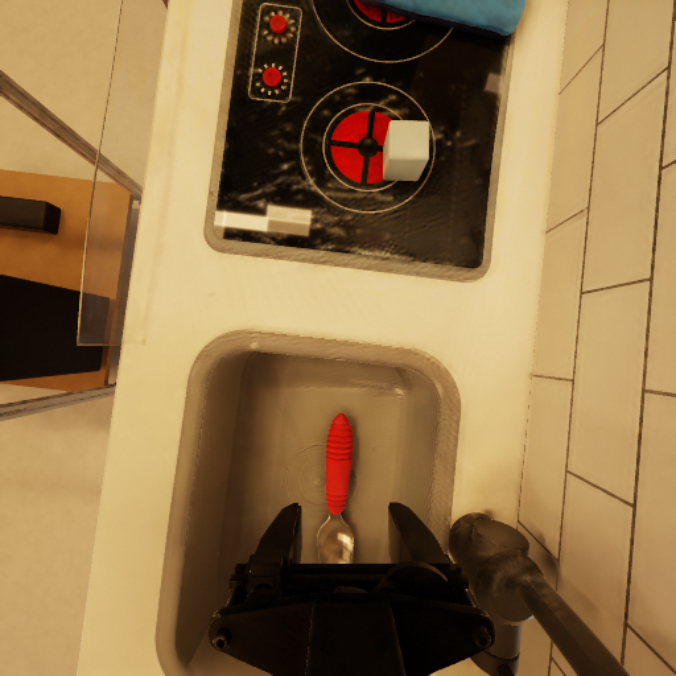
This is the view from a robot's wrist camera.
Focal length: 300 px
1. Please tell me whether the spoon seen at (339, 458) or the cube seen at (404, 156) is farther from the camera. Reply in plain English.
The spoon is more distant.
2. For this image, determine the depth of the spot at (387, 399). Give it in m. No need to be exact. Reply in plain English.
About 0.27 m.
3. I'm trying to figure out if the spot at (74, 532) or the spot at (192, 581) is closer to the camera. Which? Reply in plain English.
The closer one is the spot at (192, 581).
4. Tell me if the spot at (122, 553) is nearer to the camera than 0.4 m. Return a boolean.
True
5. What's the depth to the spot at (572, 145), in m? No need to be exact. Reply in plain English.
0.19 m, roughly.
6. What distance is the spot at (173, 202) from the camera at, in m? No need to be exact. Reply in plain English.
Its depth is about 0.20 m.
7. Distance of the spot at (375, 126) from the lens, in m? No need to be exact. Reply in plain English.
I'd say 0.20 m.
